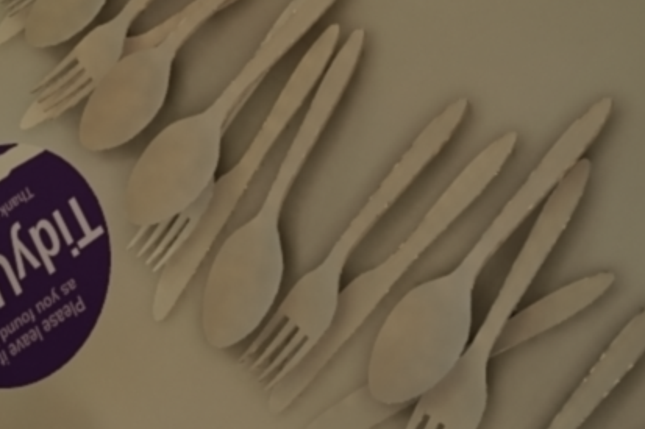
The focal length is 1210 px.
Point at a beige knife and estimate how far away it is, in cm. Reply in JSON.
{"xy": [228, 186], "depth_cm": 55.0}
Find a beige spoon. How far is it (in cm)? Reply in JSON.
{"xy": [156, 183], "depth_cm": 55.2}
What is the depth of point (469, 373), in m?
0.483
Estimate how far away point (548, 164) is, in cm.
48.5
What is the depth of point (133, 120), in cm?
57.7
